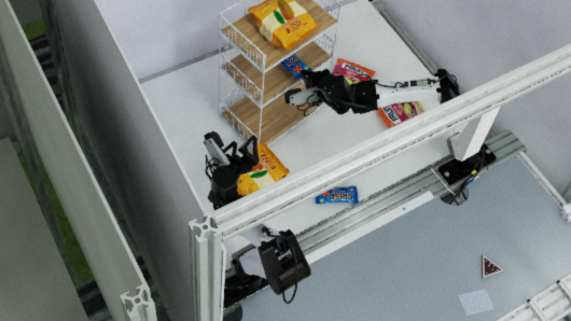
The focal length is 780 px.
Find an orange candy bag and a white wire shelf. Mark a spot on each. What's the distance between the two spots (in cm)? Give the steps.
Orange candy bag: at (281, 16), depth ≈ 219.4 cm
White wire shelf: at (261, 102), depth ≈ 226.1 cm
Difference in the image plane ≈ 25.6 cm
Depth difference = 226.1 - 219.4 = 6.7 cm
Straight-line distance = √(difference in the image plane² + depth difference²) = √(25.6² + 6.7²) = 26.5 cm
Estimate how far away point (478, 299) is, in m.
2.23
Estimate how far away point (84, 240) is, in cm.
201.9
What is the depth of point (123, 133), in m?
1.80
